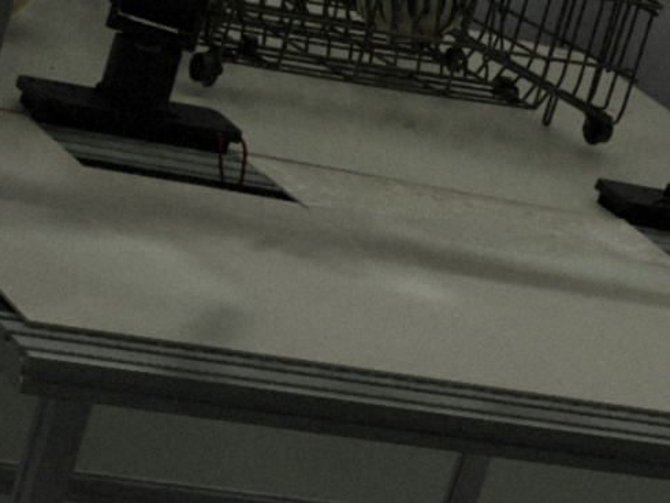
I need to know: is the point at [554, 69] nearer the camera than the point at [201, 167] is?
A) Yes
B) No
B
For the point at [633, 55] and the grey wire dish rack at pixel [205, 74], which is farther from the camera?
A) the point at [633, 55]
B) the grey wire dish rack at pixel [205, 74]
A
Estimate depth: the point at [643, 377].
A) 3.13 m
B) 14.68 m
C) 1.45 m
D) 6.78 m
A
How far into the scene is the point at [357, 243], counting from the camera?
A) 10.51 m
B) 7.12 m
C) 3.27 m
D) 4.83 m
C
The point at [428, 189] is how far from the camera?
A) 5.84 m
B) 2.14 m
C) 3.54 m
C
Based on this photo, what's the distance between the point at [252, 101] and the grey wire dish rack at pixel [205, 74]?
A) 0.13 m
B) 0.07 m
B
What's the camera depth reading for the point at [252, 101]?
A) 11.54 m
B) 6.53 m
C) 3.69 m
C
